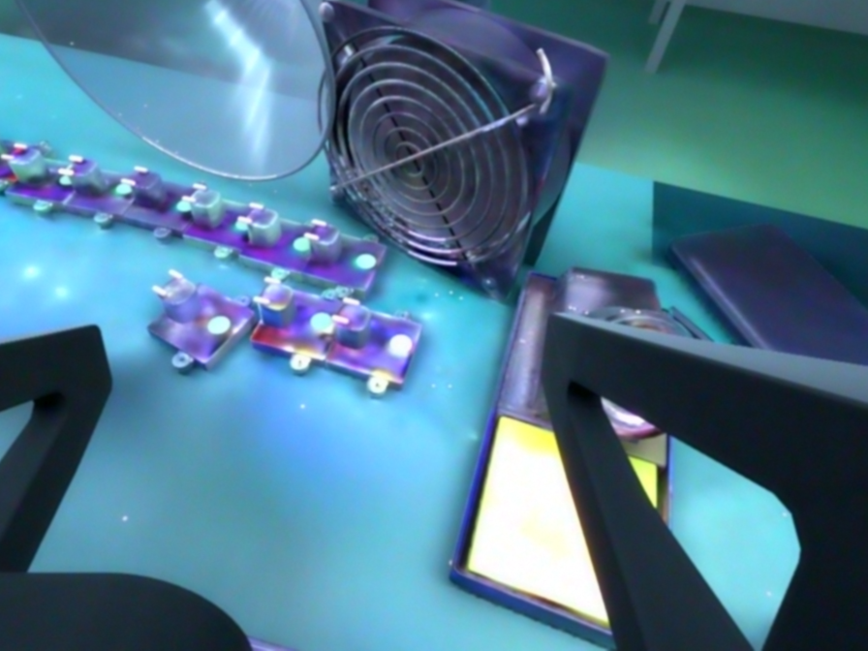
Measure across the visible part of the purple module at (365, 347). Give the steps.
Physical size ≈ 3.7 cm
Edges: (334, 341), (413, 357)
Apparent size = sqrt((413 - 334)^2 + (357 - 341)^2) = 81 px
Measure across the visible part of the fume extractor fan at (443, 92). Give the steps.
Physical size ≈ 12.6 cm
Edges: (391, 243), (474, 6)
Apparent size = sqrt((474 - 391)^2 + (243 - 6)^2) = 251 px
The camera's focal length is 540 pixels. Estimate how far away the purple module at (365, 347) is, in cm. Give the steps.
Distance from the camera = focal length * physical size / apparent size = 540 * 3.7 / 81 = 24.7 cm
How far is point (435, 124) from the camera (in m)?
0.244
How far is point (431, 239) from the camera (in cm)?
28.0
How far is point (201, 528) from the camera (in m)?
0.202
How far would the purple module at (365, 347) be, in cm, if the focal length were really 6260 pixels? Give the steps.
Distance from the camera = focal length * physical size / apparent size = 6260 * 3.7 / 81 = 286.0 cm
